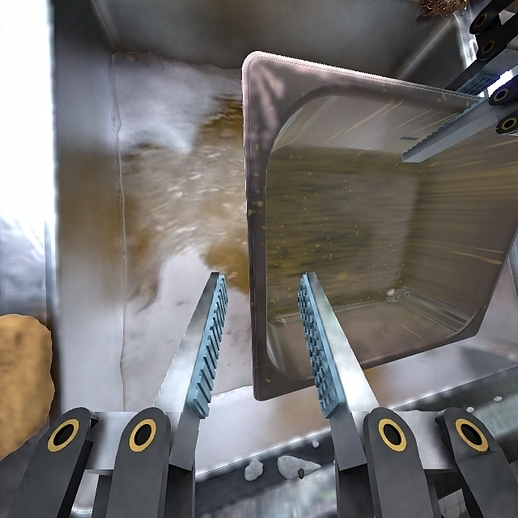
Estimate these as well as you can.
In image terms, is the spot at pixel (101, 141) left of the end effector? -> Yes.
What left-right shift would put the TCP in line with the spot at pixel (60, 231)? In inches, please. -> The lateral move that lines the hand up with the spot at pixel (60, 231) is 6.4 in to the left.
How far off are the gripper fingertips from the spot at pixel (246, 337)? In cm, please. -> The spot at pixel (246, 337) lies roughly 18.0 cm from the fingertips.
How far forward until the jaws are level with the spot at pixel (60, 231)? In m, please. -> Only counting the approach direction, the spot at pixel (60, 231) is forward of the fingertip plane by 0.052 m.
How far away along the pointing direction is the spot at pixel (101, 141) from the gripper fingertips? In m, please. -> The fingertips would draw level with the spot at pixel (101, 141) after a forward move of 0.179 m.
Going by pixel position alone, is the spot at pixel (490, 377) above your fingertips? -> No.
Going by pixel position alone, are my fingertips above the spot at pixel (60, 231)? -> No.
